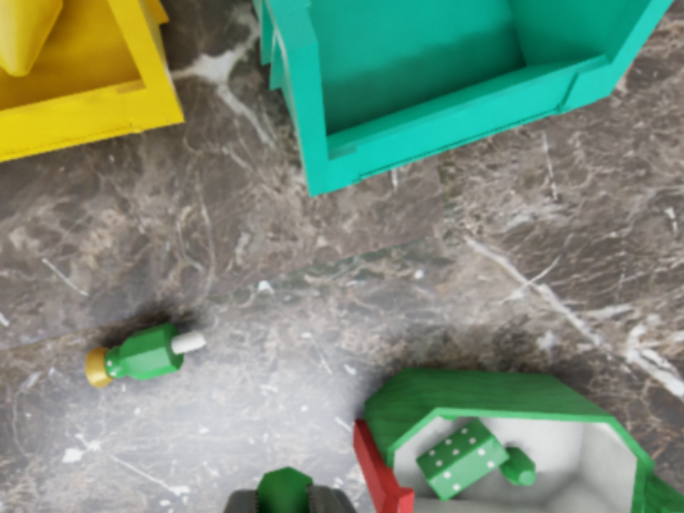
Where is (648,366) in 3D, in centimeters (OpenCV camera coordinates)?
(13.5, 4.8, 23.3)

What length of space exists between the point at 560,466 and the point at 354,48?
218 millimetres

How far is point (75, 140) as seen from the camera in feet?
0.419

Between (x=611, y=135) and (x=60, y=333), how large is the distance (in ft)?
0.898

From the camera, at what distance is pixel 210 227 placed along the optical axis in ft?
0.572

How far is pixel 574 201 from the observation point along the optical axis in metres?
0.210

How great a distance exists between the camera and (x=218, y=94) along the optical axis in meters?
0.164

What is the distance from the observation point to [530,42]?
0.183 m

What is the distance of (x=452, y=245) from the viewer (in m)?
0.202

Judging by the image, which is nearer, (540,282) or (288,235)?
(288,235)

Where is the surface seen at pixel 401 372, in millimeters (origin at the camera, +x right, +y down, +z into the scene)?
(23, 53, 205)

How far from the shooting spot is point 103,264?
166mm

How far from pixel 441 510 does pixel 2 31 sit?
10.87 inches

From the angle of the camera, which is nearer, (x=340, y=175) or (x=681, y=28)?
(x=340, y=175)

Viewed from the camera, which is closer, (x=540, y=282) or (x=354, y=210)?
(x=354, y=210)

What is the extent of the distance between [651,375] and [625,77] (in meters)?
0.140

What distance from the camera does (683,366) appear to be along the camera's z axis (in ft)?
0.777

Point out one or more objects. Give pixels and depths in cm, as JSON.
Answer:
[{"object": "long die", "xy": [435, 464], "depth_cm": 20.3}, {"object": "green box", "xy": [559, 429], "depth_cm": 22.5}]
